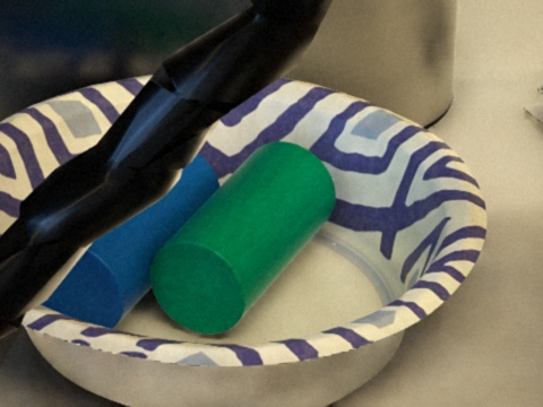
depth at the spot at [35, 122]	765 mm
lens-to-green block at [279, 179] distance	751 mm
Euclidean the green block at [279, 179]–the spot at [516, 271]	75 mm
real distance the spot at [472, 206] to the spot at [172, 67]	430 mm
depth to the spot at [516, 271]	768 mm
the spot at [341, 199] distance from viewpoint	776 mm
